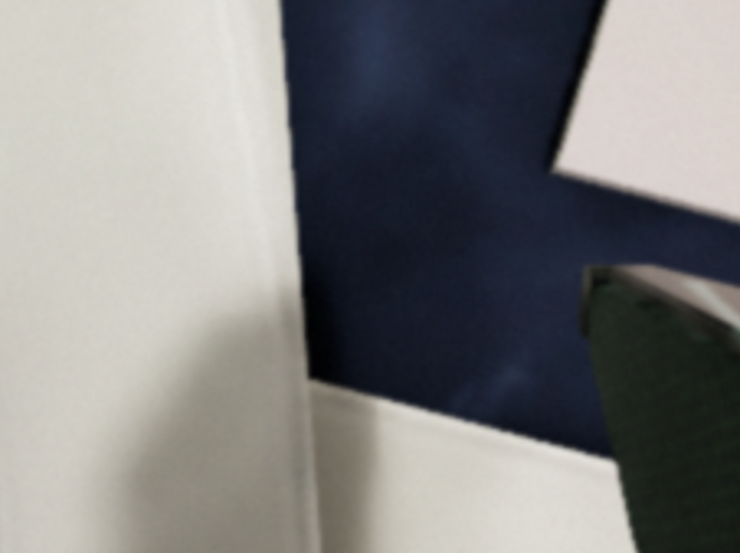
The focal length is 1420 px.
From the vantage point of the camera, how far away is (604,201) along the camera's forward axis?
0.505 ft

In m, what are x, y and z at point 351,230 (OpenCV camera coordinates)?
(-0.002, -0.005, 0.150)

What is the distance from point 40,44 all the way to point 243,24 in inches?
0.79

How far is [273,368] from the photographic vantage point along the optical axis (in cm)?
13.4

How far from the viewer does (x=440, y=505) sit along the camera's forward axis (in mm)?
141

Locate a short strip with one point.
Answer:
(705, 80)

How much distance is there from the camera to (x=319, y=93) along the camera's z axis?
0.151 metres

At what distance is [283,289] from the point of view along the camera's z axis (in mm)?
135

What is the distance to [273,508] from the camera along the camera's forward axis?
0.436ft

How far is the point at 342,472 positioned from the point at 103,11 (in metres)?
0.051

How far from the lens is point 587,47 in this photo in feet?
0.511

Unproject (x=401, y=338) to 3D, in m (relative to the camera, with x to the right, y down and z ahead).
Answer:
(0.003, 0.006, 0.149)

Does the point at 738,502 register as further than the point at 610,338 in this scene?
No

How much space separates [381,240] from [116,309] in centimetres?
3.1

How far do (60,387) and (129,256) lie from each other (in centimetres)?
1.4

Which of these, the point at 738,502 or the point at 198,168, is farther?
the point at 198,168

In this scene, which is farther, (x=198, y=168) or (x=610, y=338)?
(x=198, y=168)

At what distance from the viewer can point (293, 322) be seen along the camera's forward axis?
0.135 meters
